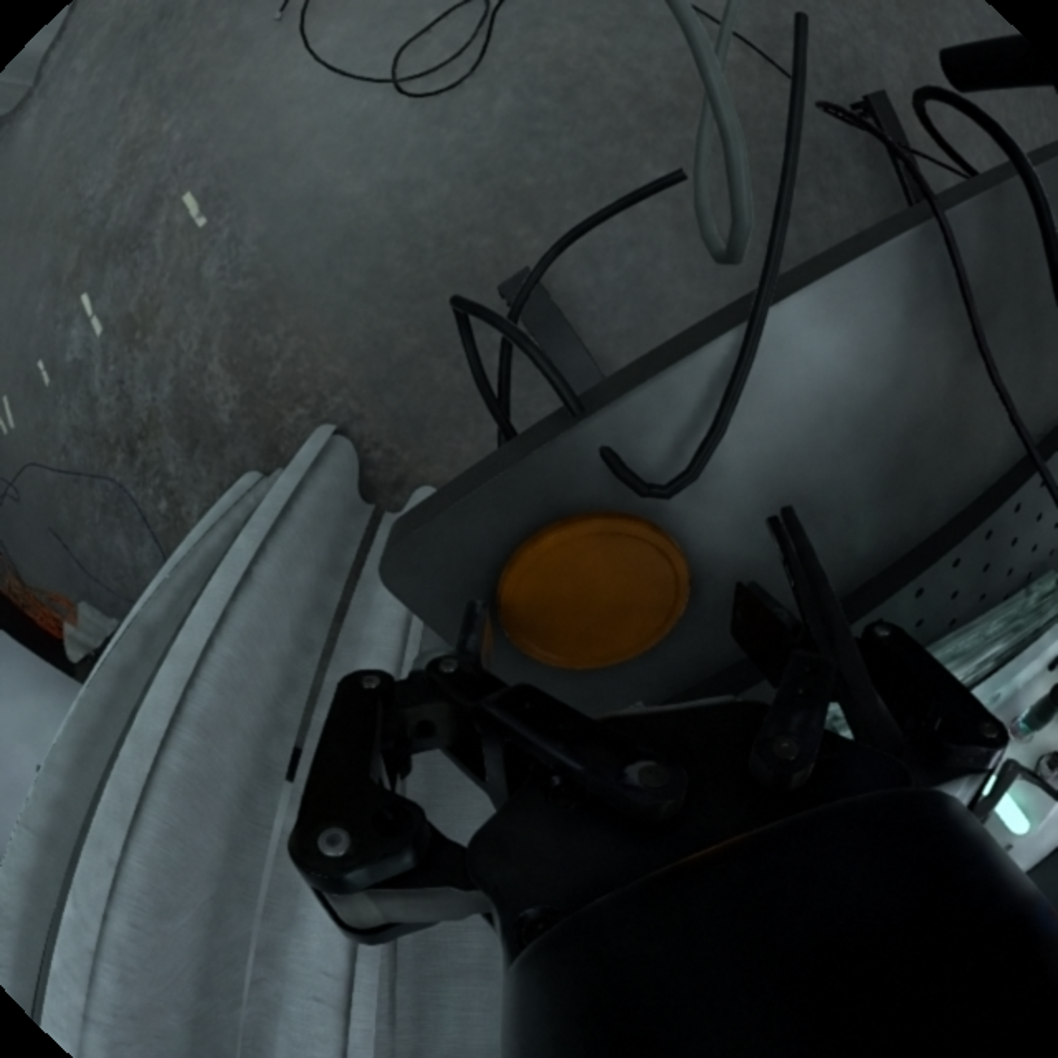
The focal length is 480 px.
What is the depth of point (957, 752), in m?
0.060
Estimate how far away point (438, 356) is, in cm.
91.9
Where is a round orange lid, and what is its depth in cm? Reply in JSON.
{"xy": [549, 600], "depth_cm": 16.2}
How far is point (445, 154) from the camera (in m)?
0.706
